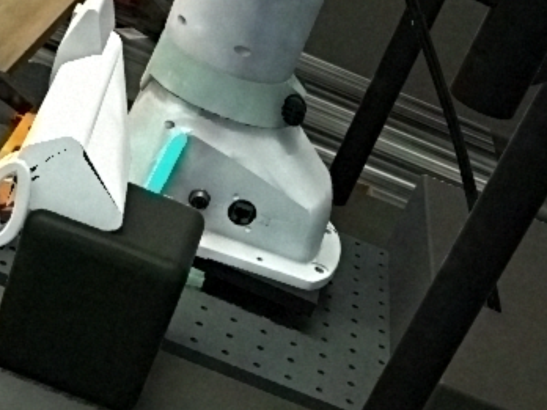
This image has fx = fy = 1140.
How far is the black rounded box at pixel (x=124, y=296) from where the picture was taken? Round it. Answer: about 72 cm
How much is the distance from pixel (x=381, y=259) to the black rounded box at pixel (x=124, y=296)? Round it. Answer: about 44 cm
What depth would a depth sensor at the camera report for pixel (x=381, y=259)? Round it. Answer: about 111 cm
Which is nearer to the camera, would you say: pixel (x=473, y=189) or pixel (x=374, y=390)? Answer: pixel (x=374, y=390)
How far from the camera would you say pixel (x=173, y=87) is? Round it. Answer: about 89 cm
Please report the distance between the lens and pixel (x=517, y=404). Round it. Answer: about 80 cm
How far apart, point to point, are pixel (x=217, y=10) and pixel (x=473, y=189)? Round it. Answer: about 24 cm
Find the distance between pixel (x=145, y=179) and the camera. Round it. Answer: about 91 cm
